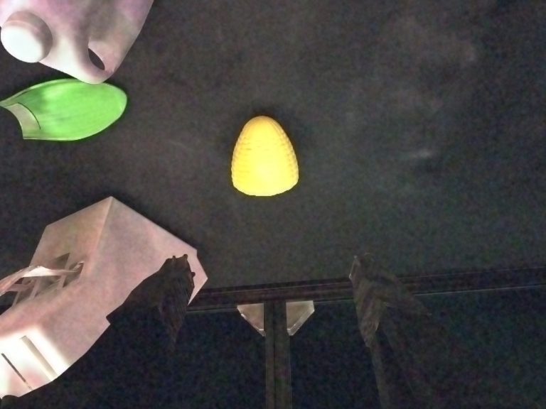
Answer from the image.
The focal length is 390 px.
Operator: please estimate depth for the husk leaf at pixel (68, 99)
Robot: 20.7 centimeters.
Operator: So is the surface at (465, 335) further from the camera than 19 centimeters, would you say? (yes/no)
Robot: Yes.
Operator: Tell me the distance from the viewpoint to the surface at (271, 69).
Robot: 19.6 centimeters.
